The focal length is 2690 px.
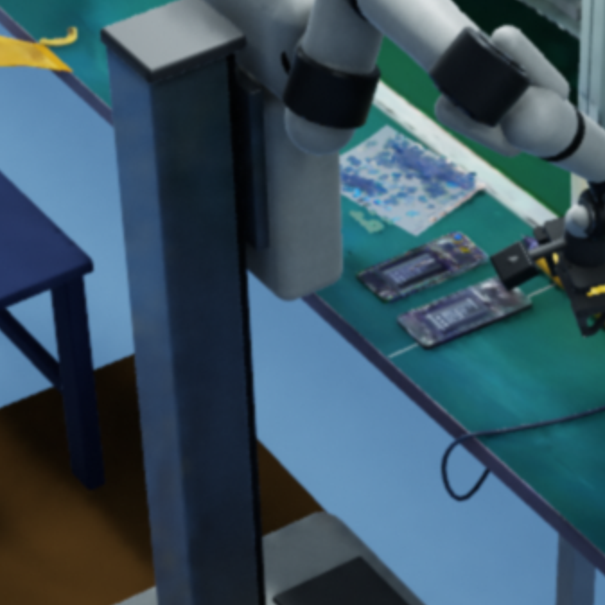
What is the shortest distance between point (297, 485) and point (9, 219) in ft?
2.040

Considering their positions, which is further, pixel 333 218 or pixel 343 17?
pixel 333 218

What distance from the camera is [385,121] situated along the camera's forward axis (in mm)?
3685

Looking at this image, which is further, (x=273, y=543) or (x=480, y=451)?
(x=273, y=543)

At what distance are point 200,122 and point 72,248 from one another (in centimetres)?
101.3

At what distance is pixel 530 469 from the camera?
10.204 feet

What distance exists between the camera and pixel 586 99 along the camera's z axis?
327.1 centimetres

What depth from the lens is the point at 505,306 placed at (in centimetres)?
334.1

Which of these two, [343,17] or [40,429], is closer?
[343,17]

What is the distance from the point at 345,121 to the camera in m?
2.899

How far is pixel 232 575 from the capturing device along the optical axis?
3412 millimetres

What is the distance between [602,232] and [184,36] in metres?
0.504

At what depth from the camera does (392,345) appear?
3299mm

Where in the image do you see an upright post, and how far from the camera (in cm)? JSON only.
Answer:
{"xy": [600, 43], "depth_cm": 320.1}

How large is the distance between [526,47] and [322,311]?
0.785 meters

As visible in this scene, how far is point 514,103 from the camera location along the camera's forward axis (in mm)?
2677

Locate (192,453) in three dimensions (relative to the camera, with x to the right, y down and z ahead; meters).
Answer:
(-0.133, 0.183, 3.254)

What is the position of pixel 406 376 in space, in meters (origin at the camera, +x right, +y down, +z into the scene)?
(0.126, 0.089, 3.252)

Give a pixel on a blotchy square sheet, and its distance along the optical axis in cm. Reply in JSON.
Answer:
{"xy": [424, 189], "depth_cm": 354.9}
